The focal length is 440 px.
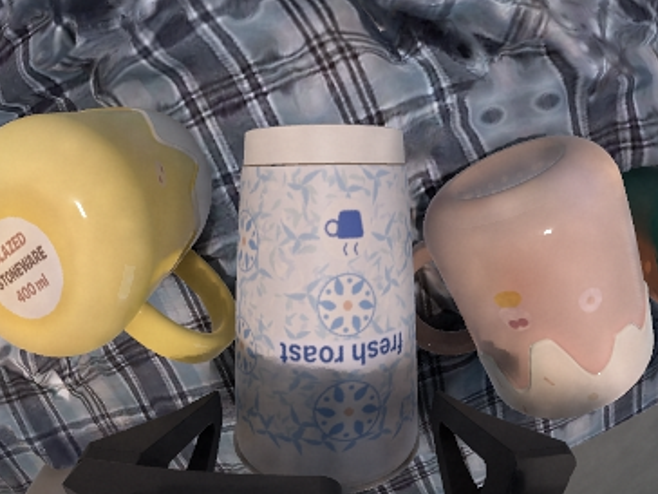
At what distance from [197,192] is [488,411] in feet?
0.683

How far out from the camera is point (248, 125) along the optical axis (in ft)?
0.631

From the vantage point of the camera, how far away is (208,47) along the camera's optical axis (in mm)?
172

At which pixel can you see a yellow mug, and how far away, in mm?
[94, 232], 111 mm

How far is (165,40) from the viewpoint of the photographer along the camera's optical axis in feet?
0.543

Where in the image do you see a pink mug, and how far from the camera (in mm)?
(525, 283), 134 mm

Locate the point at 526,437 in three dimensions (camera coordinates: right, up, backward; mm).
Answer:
(57, -52, -106)

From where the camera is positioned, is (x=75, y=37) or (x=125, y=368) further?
(x=125, y=368)

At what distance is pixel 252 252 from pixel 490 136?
12.5cm

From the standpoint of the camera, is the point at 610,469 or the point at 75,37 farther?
the point at 610,469

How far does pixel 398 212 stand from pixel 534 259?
0.049m

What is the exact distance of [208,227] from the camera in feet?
0.674

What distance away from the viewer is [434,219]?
16.0cm

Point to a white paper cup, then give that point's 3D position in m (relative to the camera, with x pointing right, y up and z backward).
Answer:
(342, 214), at (0.004, 0.010, -0.140)

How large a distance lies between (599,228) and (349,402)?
104 mm

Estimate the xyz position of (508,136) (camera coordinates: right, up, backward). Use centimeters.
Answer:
(8.5, 5.5, -19.3)

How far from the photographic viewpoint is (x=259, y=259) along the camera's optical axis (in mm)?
149

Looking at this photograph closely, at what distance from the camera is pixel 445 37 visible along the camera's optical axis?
175 mm

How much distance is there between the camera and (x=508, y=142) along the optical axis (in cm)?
19.4
